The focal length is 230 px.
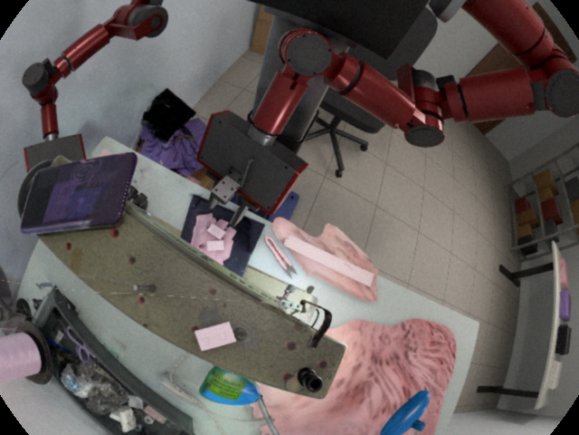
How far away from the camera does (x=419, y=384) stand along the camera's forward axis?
1.410 ft

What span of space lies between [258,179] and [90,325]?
482 mm

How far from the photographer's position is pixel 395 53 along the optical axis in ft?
3.398

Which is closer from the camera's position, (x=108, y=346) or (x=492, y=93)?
(x=492, y=93)

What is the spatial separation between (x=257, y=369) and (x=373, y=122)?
1.249m

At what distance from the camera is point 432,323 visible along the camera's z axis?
53.0cm

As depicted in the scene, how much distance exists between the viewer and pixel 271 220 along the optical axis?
130.3cm

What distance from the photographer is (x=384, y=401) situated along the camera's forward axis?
15.72 inches

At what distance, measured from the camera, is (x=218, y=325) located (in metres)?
0.187

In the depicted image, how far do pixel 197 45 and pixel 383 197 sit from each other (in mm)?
1595

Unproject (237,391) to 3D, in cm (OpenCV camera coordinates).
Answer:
(-5.3, 17.7, 18.8)

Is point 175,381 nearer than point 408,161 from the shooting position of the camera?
Yes

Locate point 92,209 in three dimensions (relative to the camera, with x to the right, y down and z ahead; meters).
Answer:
(-0.198, -0.008, 0.177)

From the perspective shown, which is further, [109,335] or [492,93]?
[109,335]

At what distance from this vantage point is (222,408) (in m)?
0.358

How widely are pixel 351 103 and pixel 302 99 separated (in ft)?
2.748

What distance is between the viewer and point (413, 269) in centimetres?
147.2
